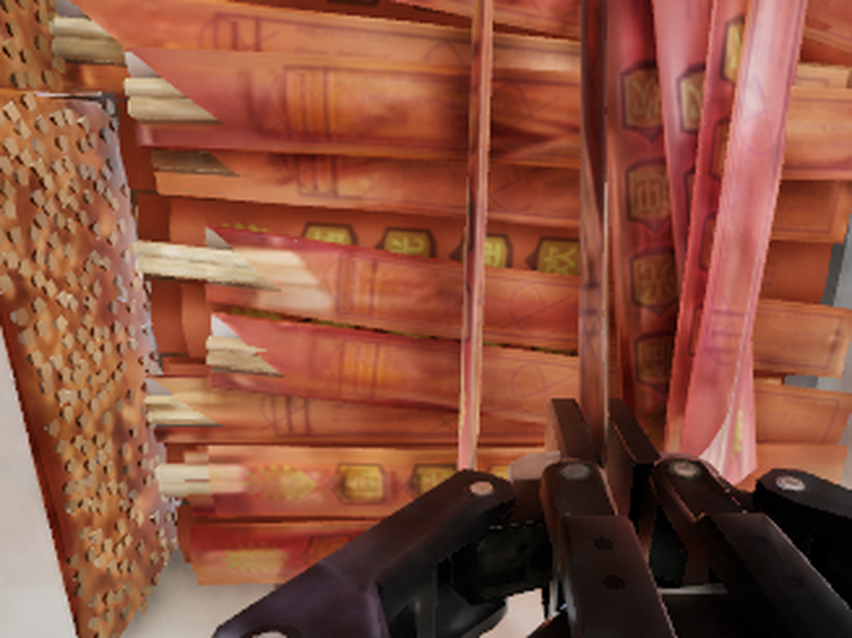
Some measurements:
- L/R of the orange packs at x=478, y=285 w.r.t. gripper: Left.
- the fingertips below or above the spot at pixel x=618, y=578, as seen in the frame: Above.
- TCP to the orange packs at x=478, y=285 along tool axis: 0.9 inches.
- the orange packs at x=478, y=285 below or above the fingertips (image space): Above.
